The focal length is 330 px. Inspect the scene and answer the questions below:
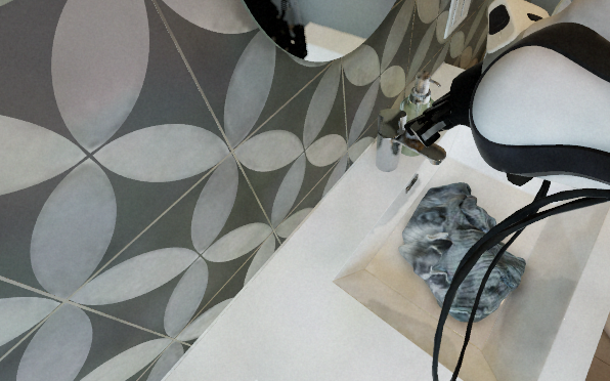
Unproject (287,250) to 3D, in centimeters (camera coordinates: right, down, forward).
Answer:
(-3.3, 11.5, 64.2)

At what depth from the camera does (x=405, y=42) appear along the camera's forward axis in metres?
0.63

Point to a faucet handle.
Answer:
(387, 119)

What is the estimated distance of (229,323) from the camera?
586 millimetres

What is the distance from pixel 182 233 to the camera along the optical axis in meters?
0.42

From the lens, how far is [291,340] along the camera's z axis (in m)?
0.55

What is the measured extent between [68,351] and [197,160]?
0.809ft

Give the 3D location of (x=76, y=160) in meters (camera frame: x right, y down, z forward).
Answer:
(-0.185, -0.025, 0.277)

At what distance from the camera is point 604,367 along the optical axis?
115.8 cm

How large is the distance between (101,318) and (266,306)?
0.878 feet

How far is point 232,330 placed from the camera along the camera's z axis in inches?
22.77

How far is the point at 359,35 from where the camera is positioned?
47.8 centimetres

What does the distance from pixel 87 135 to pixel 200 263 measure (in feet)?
0.82

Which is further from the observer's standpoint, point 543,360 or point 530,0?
point 530,0

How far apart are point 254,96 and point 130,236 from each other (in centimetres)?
20.4

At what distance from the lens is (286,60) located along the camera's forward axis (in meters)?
0.41

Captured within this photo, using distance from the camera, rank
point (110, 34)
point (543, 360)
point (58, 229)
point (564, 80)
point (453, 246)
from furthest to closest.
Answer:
point (453, 246), point (543, 360), point (58, 229), point (110, 34), point (564, 80)

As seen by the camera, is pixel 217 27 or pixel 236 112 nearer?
pixel 217 27
